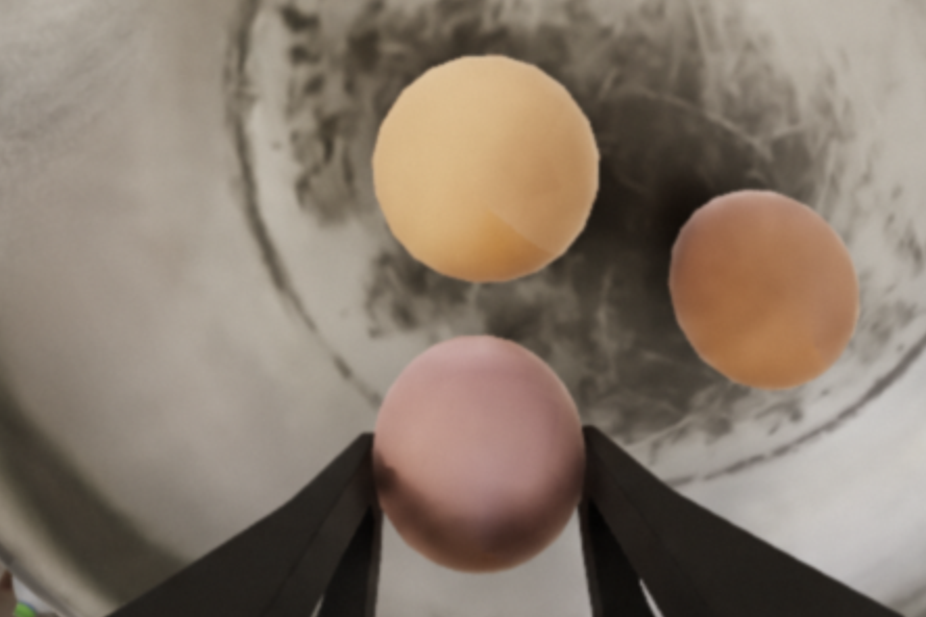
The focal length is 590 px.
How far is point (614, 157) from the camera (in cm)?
13.6
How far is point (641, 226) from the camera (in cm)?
14.5
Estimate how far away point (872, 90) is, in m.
0.123
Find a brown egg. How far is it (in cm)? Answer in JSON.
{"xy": [476, 499], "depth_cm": 8.9}
